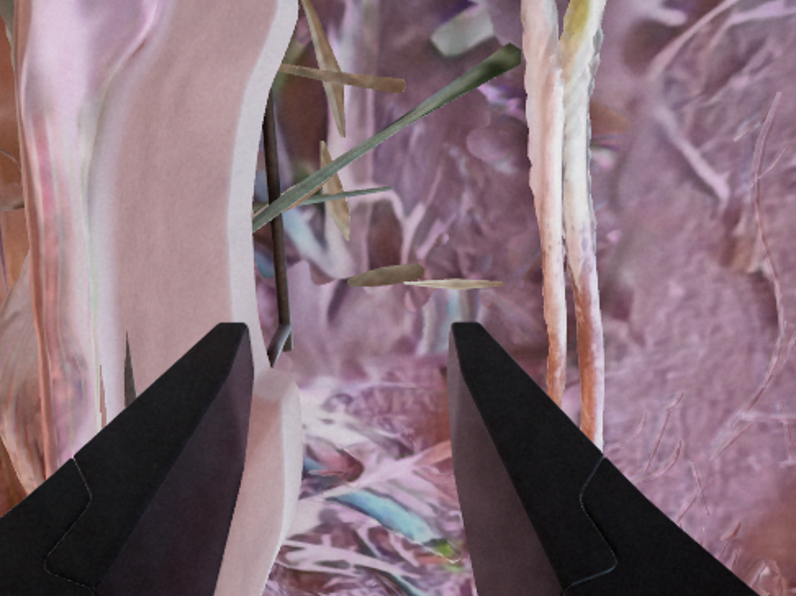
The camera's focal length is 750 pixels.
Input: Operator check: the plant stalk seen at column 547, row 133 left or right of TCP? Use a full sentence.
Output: It's right for the plant stalk seen at column 547, row 133.
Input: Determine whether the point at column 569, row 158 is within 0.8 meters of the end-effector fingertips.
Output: yes
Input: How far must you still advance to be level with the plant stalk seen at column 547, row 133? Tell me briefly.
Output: Estimated 0.297 meters.
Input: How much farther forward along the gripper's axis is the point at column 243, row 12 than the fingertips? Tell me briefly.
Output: Approximately 0.162 meters.
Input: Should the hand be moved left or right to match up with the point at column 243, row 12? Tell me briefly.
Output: Left, as far as I can tell.
